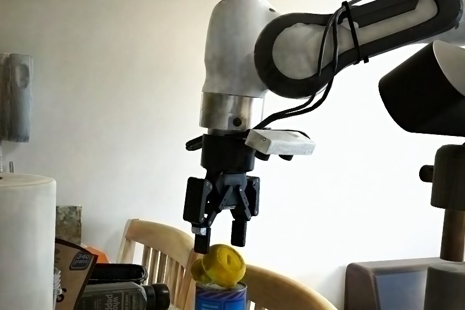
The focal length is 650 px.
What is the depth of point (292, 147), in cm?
86.3
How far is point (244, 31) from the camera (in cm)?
84.5
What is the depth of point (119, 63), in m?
1.75
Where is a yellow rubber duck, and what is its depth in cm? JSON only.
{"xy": [209, 268], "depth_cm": 90.5}
